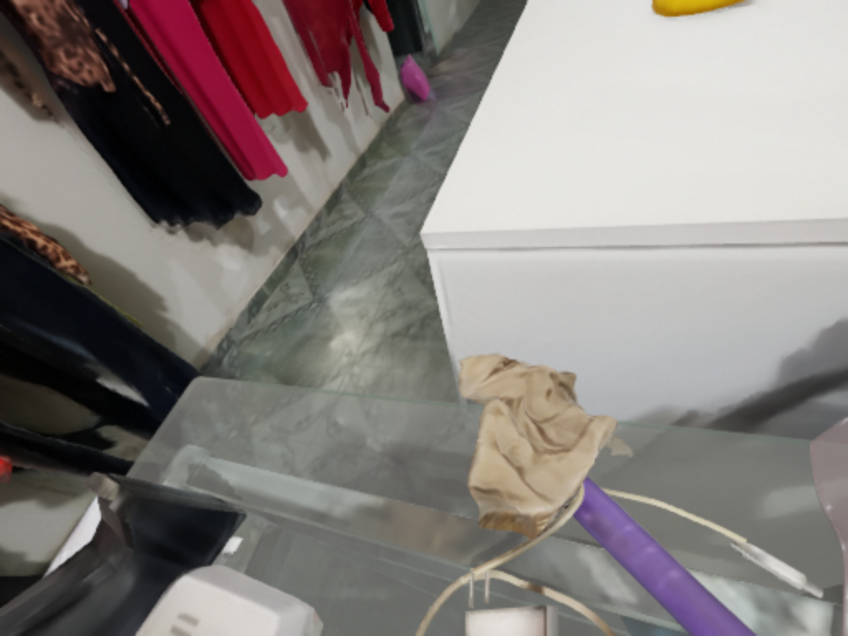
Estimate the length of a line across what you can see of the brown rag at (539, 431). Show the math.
Actual size: about 8.8 cm
Edges: (534, 366), (548, 523)
Size in the image = sqrt((548 - 534)^2 + (523 - 366)^2) = 158 px
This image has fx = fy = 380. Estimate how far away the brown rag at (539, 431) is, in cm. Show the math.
Depth = focal length * actual size / size in the image = 380 * 8.8 / 158 = 21.2 cm
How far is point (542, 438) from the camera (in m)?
0.215
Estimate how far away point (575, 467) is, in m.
0.201
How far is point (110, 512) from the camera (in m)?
0.222
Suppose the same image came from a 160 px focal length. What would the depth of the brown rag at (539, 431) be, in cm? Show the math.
Depth = focal length * actual size / size in the image = 160 * 8.8 / 158 = 8.9 cm
